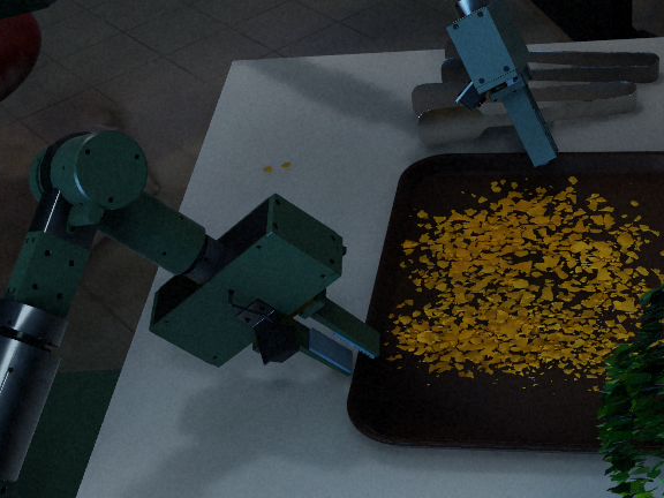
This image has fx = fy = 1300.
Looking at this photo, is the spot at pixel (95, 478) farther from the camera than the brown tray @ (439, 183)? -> Nope.
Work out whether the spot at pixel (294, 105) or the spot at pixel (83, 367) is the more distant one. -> The spot at pixel (83, 367).
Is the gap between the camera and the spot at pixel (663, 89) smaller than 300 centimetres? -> Yep.
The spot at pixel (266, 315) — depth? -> ~101.5 centimetres.
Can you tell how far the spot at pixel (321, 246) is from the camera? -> ~99.0 centimetres.
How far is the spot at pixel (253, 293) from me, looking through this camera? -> ~100.5 centimetres.
